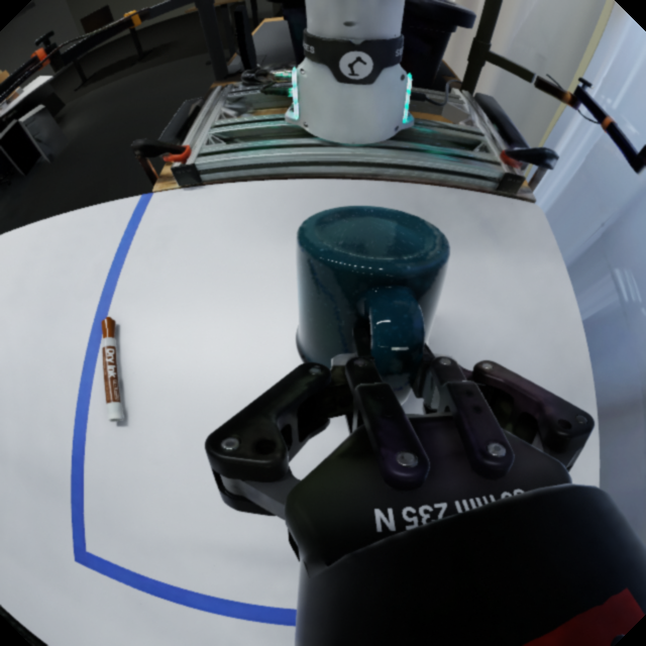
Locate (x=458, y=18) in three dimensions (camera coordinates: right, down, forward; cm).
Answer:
(23.8, -53.2, 28.8)

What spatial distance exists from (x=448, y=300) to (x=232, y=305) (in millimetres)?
230

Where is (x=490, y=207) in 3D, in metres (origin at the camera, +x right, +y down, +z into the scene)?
(0.236, -0.163, 0.356)

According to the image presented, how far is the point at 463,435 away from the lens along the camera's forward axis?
0.076 metres

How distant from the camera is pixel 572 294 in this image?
307 mm

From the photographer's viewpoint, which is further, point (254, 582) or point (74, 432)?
point (74, 432)

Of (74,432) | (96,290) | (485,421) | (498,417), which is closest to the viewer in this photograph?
(485,421)

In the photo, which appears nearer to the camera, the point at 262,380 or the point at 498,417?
the point at 498,417

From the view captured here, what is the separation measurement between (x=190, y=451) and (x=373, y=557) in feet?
0.884

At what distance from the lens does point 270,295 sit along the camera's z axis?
30.8 centimetres

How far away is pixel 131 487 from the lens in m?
0.233

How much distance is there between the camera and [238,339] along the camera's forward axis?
0.953 feet

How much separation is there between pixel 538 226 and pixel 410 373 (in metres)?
0.388

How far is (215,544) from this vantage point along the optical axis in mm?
216

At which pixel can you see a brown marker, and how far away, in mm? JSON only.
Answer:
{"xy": [110, 353], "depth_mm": 269}

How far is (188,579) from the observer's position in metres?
0.198

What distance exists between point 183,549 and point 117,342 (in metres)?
0.236

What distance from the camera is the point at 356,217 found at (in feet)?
0.636
